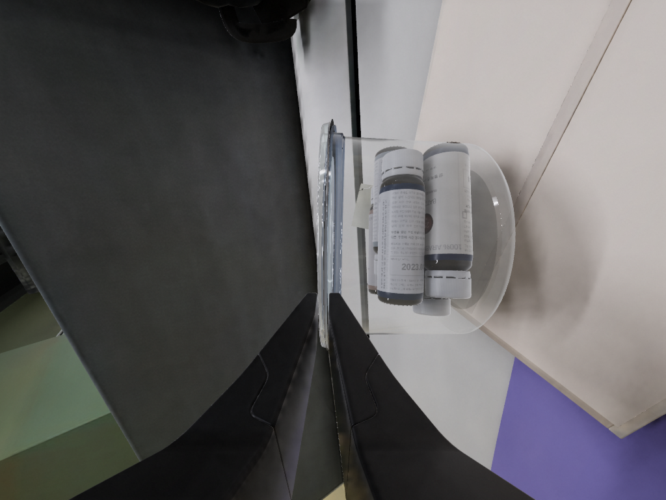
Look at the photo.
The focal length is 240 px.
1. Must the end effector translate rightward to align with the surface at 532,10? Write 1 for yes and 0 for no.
1
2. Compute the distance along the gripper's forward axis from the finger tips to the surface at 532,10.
7.9 cm
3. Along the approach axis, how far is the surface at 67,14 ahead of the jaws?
28.5 cm
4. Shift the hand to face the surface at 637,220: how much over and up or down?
right: 13.1 cm and up: 2.8 cm
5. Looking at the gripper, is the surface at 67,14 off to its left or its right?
left
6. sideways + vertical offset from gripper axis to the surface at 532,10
right: 9.8 cm and up: 10.9 cm
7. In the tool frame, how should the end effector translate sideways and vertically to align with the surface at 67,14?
left: 29.3 cm and up: 16.7 cm
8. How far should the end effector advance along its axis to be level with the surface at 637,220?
1.9 cm
